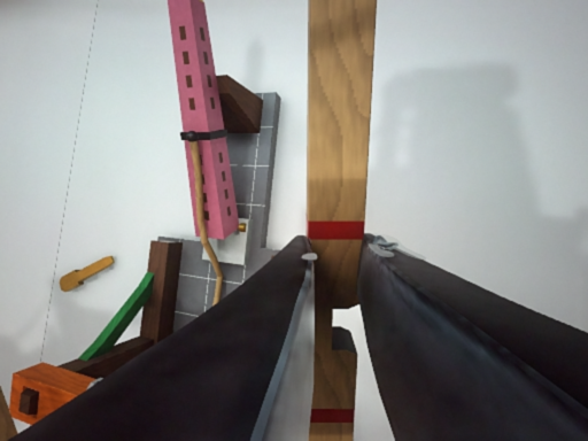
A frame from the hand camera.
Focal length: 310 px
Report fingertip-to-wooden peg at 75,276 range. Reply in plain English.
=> Straight-line range from the fingertips to the wooden peg at 75,276: 33.4 cm.
